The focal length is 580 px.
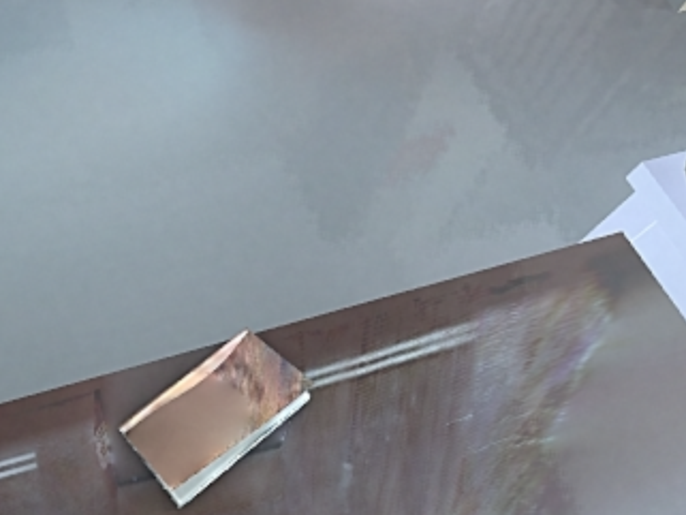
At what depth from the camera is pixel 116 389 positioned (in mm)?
702

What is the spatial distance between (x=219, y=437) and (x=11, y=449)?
0.274 metres

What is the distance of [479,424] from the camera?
793 mm

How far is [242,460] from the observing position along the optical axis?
69.6 centimetres

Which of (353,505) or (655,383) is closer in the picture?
(353,505)

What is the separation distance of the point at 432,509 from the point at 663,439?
29.7cm

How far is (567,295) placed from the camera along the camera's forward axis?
91.9 centimetres

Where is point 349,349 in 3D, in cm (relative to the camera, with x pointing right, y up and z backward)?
(-0.2, -13.2, -80.7)

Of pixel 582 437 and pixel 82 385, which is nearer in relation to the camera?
pixel 82 385

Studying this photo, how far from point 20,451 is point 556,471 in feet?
2.167

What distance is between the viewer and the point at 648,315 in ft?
3.041

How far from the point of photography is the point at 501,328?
87.2 cm

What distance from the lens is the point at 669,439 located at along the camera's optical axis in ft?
2.751

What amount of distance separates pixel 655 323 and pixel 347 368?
406 mm

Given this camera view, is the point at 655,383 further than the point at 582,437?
Yes

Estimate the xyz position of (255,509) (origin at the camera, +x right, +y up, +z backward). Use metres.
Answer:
(-0.106, -0.310, -0.670)

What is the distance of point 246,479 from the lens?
2.250 ft

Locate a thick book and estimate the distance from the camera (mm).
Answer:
(236, 377), 713 mm
